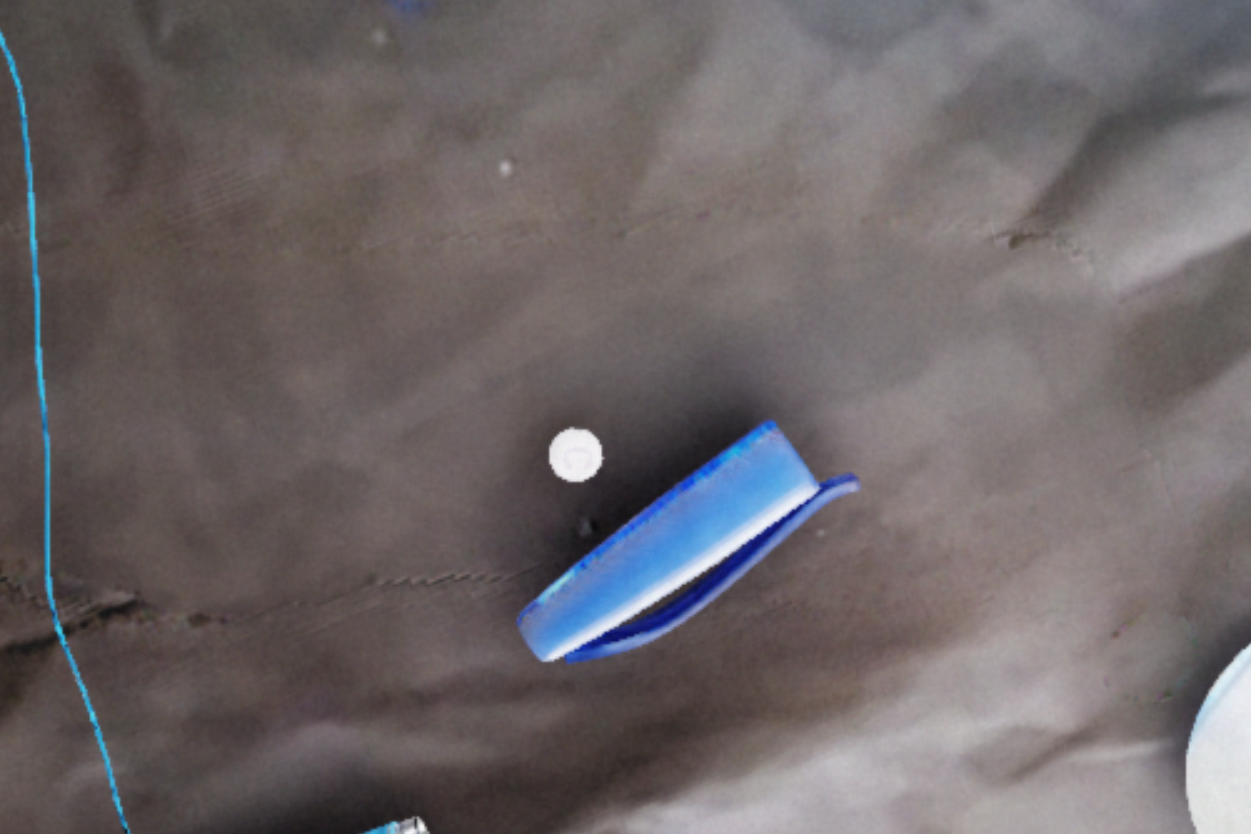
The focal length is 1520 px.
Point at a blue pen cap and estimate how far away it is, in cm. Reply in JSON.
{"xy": [615, 583], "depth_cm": 19.3}
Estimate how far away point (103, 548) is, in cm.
19.0
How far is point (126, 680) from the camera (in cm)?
19.5
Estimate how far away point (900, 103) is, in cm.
19.6
